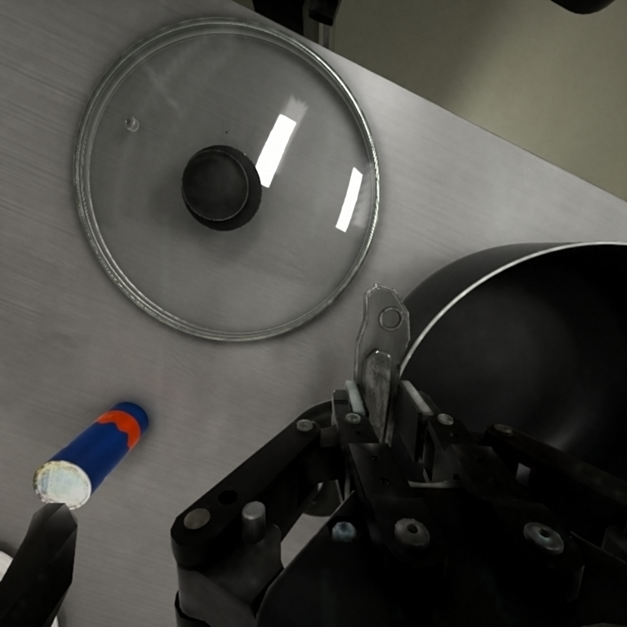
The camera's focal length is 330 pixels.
Prompt: Tell me how far into the scene the glass pot lid sits, measured from the camera. I need it in centimetres.
Response: approx. 22.0 centimeters

Prompt: Grasp planning: width of the small blue shaker in centimetres?
Response: approx. 4.0 centimeters

Prompt: I'm wondering whether the glass pot lid is less wide than 10 centimeters. Answer yes or no.
Response: no

Prompt: Camera distance of the small blue shaker in centimetres?
Response: approx. 23.7 centimeters

